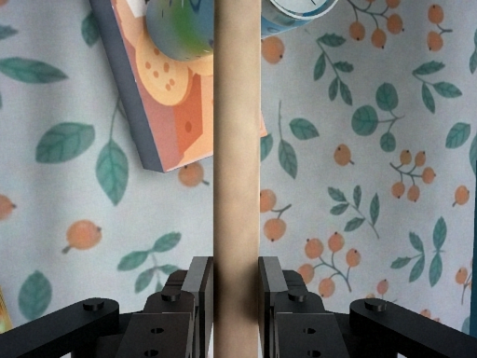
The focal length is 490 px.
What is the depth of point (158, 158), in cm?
34.9
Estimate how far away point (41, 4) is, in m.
0.349
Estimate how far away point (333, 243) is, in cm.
49.5
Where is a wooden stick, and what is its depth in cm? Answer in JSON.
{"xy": [230, 161], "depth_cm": 15.7}
